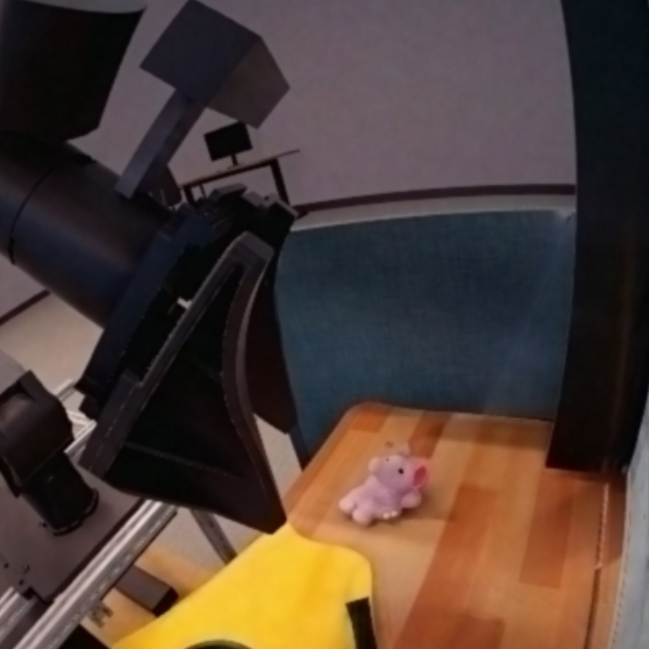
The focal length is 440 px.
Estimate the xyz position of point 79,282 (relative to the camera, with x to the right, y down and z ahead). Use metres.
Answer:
(-0.089, -0.018, 0.146)

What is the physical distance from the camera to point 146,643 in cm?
23.2

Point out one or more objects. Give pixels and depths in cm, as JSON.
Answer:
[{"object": "plush animal toy", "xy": [392, 481], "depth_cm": 30.0}]

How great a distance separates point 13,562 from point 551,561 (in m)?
0.456

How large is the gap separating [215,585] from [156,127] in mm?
292

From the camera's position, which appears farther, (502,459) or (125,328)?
(502,459)

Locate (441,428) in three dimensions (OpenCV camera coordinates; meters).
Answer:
(0.107, 0.093, 0.385)

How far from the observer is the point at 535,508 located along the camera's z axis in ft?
0.908

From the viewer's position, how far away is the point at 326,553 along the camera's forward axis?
28.3cm

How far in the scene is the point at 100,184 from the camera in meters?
0.149

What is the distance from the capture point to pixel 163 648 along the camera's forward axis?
22.8cm

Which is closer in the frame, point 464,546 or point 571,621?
point 571,621

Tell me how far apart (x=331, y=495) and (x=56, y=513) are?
253 millimetres

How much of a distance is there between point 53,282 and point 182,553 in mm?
1025

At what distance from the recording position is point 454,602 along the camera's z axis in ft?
0.747

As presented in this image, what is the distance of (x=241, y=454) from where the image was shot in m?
0.153

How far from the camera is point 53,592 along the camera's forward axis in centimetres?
26.4

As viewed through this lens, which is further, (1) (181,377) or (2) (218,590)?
(2) (218,590)
